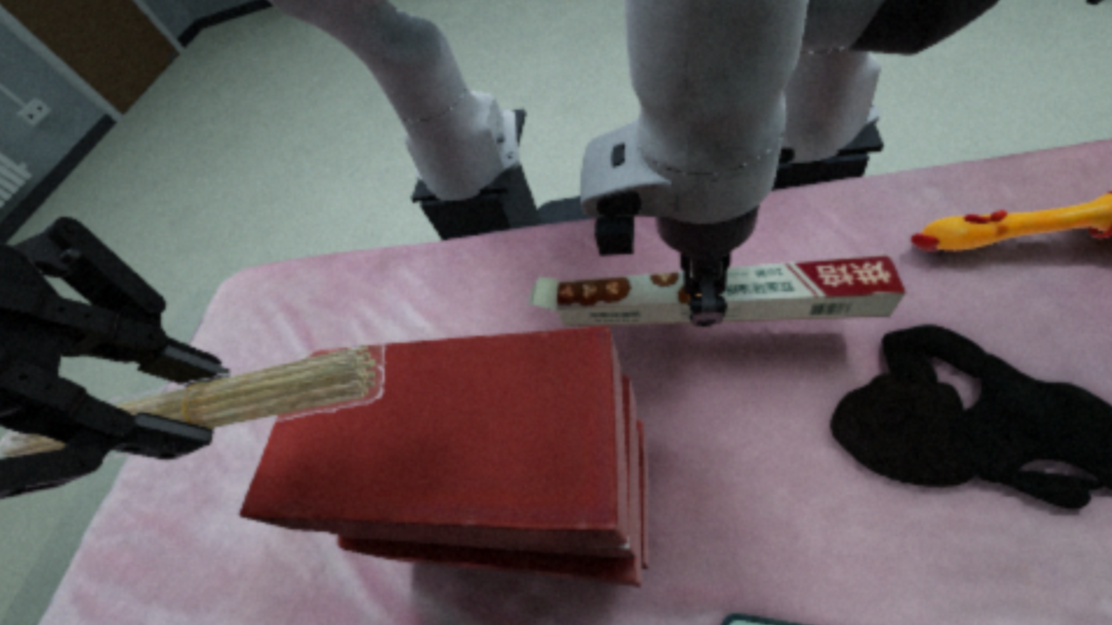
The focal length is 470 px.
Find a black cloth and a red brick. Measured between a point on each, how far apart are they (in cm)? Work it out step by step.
Black cloth: at (1054, 418), depth ≈ 37.2 cm
Red brick: at (542, 432), depth ≈ 27.0 cm
Gap in the image plane ≈ 41.3 cm
Depth gap = 37.2 - 27.0 = 10.2 cm
Straight-line distance = √(gap in the image plane² + depth gap²) = √(41.3² + 10.2²) = 42.5 cm
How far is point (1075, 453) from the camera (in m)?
0.359
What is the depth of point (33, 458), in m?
0.182
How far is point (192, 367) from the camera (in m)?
0.250
